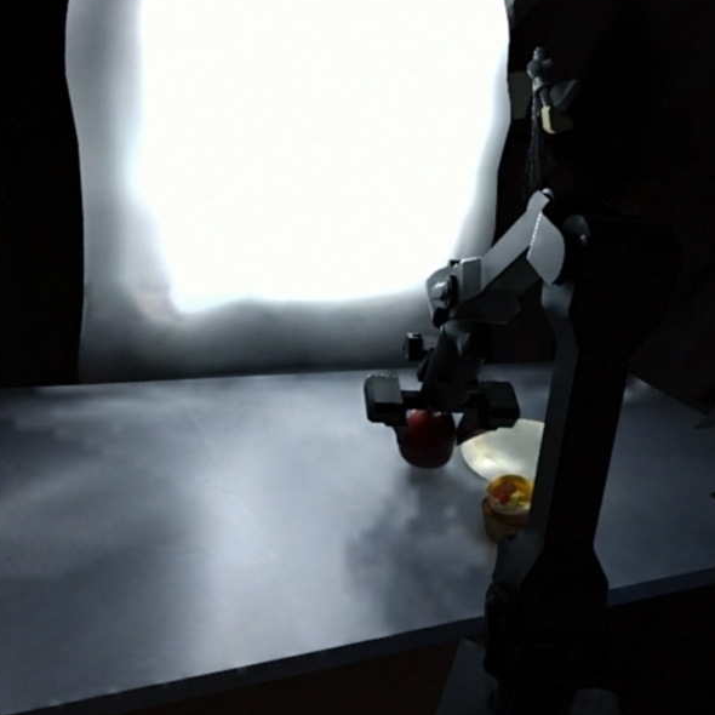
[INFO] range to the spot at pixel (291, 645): 58.0 cm
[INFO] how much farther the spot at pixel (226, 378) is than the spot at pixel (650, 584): 37.1 cm
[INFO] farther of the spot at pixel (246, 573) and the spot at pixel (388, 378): The spot at pixel (388, 378)
